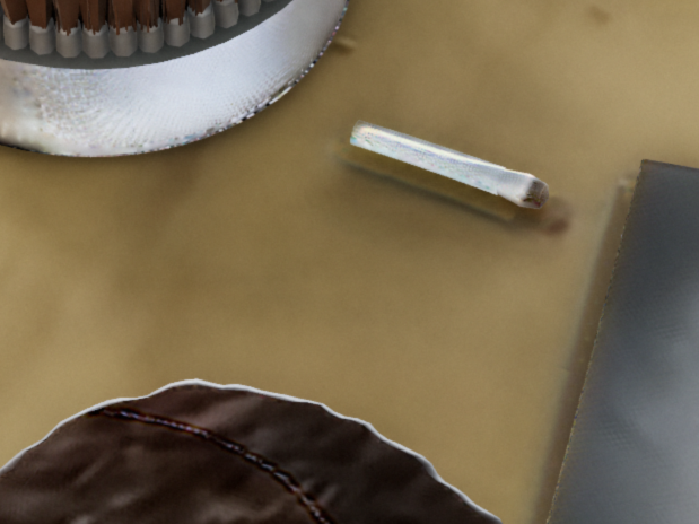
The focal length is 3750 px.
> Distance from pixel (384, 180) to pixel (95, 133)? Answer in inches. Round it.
2in
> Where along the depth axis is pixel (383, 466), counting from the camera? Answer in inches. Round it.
19in
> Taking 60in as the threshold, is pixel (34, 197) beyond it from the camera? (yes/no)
no
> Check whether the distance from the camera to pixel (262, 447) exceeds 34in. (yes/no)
no
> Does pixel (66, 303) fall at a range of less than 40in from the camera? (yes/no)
yes
